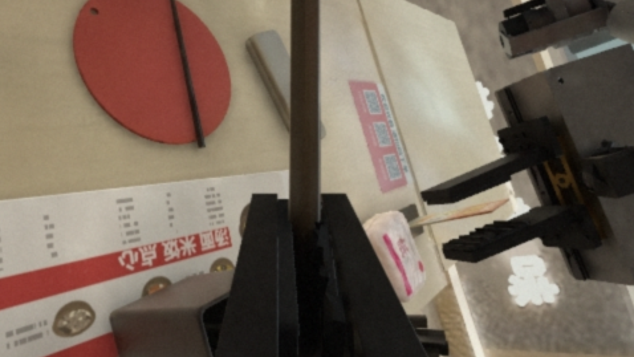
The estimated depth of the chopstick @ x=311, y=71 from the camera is 8 cm.
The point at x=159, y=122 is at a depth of 37 cm.
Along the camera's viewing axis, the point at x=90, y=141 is 32 cm out.
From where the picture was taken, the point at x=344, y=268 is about 7 cm away.
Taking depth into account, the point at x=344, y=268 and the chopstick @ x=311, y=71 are 4 cm apart.
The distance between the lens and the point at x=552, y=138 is 27 cm.
